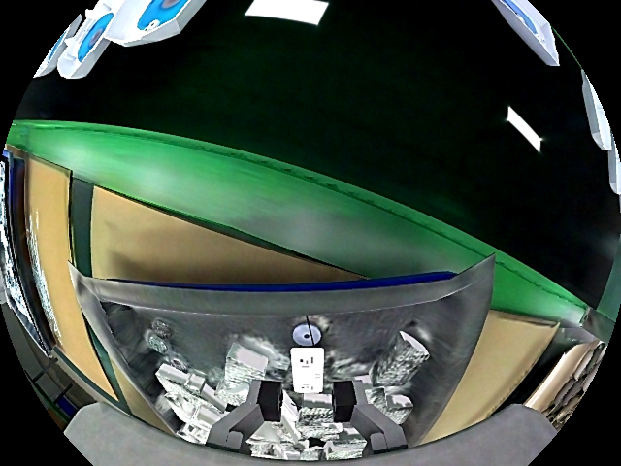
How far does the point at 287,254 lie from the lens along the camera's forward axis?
4.44 inches

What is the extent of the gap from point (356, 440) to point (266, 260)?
0.182 m

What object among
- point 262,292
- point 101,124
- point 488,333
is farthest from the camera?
point 488,333

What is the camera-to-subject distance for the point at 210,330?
0.385 feet

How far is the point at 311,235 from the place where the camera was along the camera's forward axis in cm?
11.2

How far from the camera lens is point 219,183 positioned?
0.106m

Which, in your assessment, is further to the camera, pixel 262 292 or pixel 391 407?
pixel 391 407

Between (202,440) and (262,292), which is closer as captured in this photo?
(262,292)

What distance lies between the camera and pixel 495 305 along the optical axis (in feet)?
0.410

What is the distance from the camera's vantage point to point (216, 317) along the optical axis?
11.2 cm

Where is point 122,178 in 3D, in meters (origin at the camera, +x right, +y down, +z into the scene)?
(-0.123, -0.036, 0.104)

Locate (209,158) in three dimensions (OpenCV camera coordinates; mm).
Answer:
(-54, -39, 103)

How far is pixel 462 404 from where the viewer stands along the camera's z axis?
0.154m

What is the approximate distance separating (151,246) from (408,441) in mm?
261

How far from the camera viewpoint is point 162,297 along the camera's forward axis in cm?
8.0

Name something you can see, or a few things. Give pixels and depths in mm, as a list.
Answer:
- white block (302, 364): 108 mm
- cardboard sheet (78, 316): 130 mm

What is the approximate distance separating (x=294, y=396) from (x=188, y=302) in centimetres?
11.3

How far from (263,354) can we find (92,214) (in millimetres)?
162
